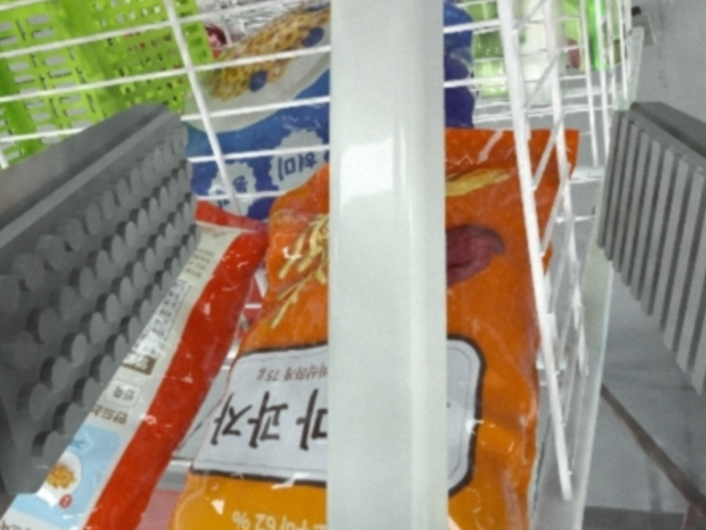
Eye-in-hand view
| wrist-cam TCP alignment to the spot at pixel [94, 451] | left: 13.3 centimeters / down: 16.7 centimeters |
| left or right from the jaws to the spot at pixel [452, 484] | right |
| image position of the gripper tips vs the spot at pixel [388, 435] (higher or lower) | higher |
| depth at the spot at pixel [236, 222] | 36.0 centimeters |
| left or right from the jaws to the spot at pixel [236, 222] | left |
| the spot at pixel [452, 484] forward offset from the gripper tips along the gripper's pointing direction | 5.0 centimeters |
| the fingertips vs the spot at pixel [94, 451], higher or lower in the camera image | higher |
